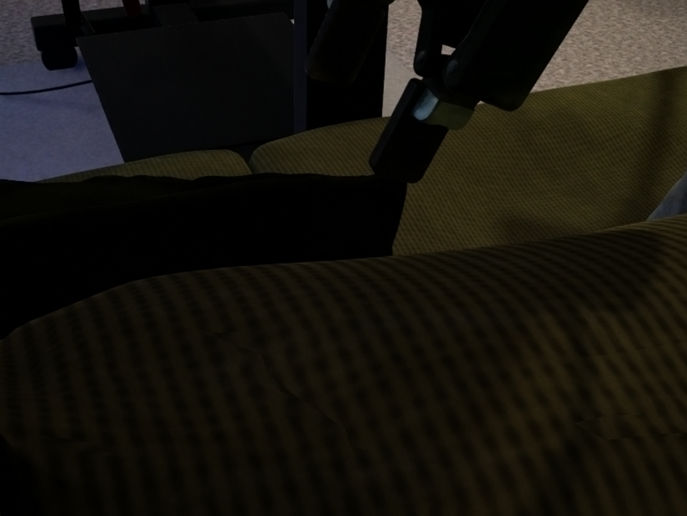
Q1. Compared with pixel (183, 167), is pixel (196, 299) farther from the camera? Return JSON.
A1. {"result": false}

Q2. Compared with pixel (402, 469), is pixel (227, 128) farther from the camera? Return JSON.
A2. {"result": true}

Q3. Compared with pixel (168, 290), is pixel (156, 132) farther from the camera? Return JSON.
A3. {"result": true}

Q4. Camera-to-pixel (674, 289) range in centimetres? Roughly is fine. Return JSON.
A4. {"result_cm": 27}

